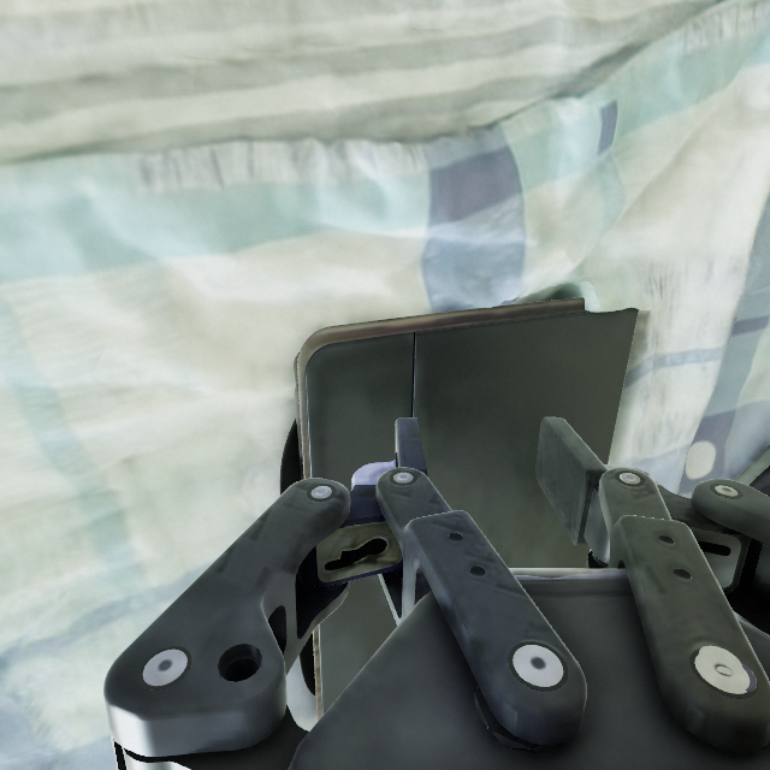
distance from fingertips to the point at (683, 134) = 24.3 cm
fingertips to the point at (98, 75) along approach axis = 5.7 cm
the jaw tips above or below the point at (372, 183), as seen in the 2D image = Below
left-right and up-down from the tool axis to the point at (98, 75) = Left: 12.8 cm, then up: 11.5 cm
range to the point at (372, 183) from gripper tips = 12.4 cm
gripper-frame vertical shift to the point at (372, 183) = Up: 8.1 cm
